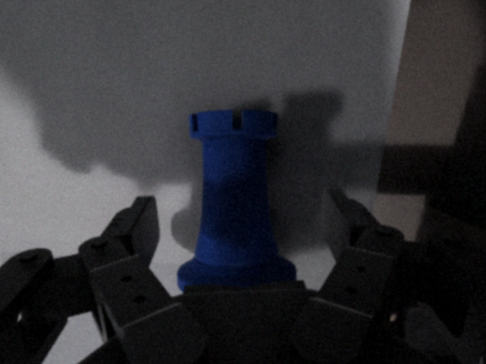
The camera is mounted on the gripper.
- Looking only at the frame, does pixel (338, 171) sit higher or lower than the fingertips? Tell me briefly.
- In the frame, pixel (338, 171) appears higher than the fingertips.
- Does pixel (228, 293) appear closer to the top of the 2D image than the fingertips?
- No.
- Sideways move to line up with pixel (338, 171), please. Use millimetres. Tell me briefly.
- Roughly 55 mm to the right.
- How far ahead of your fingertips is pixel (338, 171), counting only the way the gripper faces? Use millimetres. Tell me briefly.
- Still 39 mm.
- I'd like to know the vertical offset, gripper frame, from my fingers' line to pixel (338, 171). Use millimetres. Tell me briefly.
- 5 mm up in the tool frame.
